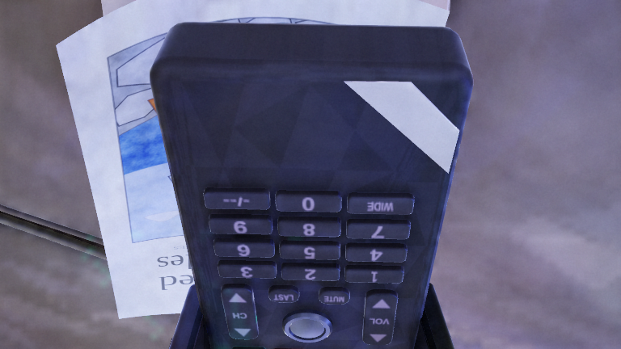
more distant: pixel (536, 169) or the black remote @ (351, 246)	pixel (536, 169)
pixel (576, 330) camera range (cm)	31.0
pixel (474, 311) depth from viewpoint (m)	0.317
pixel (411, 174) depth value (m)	0.107
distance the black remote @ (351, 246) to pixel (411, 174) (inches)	0.9
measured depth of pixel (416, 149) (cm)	10.3
